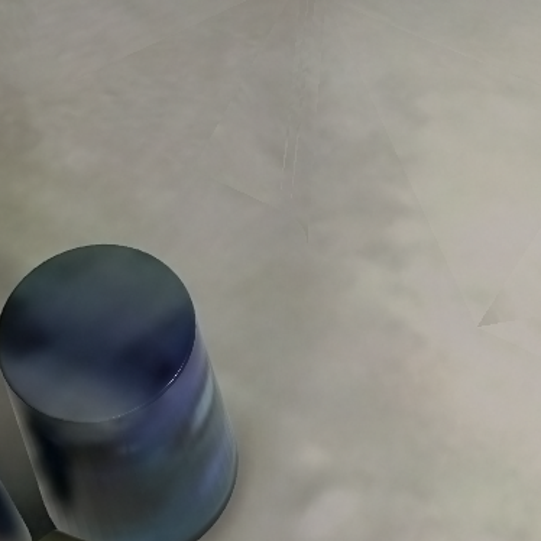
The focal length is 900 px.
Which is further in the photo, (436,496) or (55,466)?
(436,496)

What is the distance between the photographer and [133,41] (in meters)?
0.51

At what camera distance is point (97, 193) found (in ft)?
1.50

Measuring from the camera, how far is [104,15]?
0.51 metres

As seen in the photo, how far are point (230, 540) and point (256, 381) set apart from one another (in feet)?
0.23

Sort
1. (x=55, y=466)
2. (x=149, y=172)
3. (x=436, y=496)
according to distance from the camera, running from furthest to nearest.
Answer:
(x=149, y=172) > (x=436, y=496) > (x=55, y=466)

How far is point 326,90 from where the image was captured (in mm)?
495

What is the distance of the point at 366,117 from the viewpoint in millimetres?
487

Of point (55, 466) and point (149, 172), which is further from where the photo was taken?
point (149, 172)

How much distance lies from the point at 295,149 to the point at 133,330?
0.22 m

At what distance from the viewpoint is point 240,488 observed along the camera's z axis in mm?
388

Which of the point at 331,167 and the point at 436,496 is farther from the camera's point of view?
the point at 331,167

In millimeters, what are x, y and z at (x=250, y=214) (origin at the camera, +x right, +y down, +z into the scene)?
(-10, -28, 454)

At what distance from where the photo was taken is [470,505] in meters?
0.39

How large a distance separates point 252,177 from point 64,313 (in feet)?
0.68

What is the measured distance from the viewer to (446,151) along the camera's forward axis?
1.568 ft

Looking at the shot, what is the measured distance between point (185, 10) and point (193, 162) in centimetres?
10.8

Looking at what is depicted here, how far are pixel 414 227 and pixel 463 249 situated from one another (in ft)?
0.09

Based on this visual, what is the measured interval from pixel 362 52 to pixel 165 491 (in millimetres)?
292

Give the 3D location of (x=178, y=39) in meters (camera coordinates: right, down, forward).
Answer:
(-0.052, -0.131, 0.508)

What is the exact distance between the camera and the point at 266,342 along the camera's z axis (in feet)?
1.38

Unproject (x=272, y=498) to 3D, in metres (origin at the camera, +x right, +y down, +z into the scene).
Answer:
(0.001, 0.096, 0.387)

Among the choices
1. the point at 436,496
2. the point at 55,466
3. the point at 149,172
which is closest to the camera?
the point at 55,466
